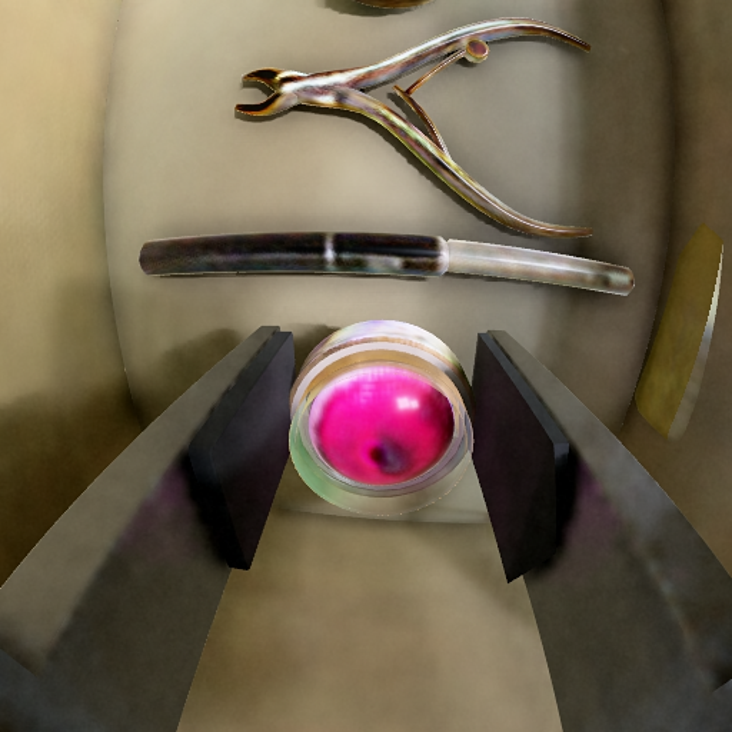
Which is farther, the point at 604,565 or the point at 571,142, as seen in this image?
the point at 571,142

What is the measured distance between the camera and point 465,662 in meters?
0.077

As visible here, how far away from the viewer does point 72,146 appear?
7.0cm

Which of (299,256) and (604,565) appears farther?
(299,256)

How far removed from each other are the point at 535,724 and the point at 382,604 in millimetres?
60

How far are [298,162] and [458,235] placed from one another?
4.8cm

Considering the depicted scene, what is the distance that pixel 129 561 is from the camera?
0.024 metres

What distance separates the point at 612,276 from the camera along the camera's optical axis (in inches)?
3.38

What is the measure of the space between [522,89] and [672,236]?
0.067 metres

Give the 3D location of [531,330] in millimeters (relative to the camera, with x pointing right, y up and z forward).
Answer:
(50, 11, 103)

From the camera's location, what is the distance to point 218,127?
0.273ft

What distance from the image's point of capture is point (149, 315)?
0.106 meters

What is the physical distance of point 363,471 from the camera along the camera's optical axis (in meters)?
0.071

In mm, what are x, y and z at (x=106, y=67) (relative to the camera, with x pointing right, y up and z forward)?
(-84, 97, 70)

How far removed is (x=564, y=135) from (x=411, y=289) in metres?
0.065

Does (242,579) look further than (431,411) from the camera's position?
Yes

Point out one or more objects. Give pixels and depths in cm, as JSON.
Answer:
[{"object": "metal cuticle nippers", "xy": [296, 87], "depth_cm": 7.4}, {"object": "pink pot", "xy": [345, 436], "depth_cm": 6.7}]

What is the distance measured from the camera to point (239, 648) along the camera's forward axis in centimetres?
7.6
